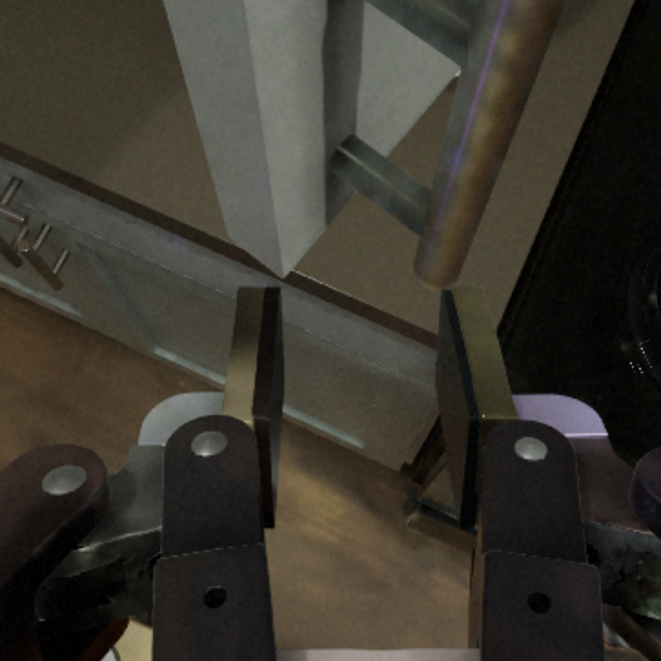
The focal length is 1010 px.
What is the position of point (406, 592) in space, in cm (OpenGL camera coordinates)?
(11.5, -39.3, -155.7)

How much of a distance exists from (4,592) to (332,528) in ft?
4.891

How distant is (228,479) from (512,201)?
0.640m

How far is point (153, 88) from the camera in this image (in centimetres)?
76.5

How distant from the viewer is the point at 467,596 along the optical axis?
155.6 cm

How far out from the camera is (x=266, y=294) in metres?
0.166

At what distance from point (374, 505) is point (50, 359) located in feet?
1.874

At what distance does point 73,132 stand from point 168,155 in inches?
2.97

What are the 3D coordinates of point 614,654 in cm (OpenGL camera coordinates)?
(42.0, -47.7, -153.5)

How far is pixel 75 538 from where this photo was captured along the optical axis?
0.410 feet

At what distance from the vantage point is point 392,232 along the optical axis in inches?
28.92

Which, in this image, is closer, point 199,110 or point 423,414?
point 199,110

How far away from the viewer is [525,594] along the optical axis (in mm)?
107

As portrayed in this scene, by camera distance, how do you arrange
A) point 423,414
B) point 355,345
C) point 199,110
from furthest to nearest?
point 423,414 > point 355,345 > point 199,110

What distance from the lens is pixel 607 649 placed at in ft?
5.042

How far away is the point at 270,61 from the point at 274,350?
1.82 inches

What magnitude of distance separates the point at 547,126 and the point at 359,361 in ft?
0.971

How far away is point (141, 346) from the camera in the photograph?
1.471 m

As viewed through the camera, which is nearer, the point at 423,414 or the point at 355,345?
the point at 355,345

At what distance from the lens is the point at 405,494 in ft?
5.230

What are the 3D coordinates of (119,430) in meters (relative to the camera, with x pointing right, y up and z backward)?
(-0.335, -0.157, -1.620)

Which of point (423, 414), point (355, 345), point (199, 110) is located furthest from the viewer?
point (423, 414)
